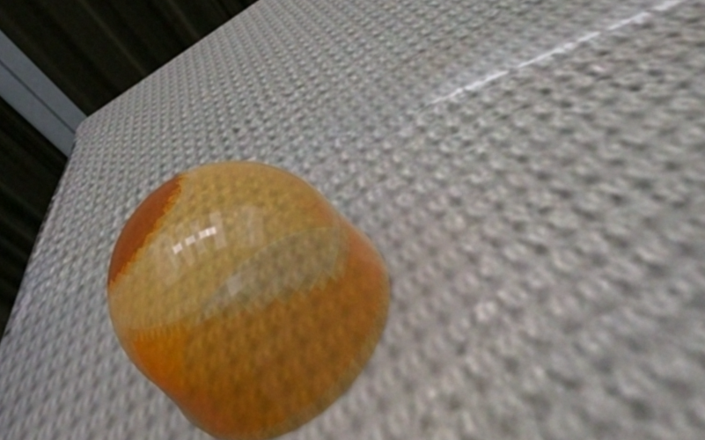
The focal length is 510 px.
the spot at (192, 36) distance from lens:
87.1 cm
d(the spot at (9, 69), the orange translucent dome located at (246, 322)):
72.3 cm
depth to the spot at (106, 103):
76.5 cm
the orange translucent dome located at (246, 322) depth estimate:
11.7 cm
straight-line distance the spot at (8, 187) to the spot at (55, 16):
29.7 cm
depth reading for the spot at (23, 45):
67.6 cm
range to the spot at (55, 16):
70.5 cm
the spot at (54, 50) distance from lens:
70.6 cm
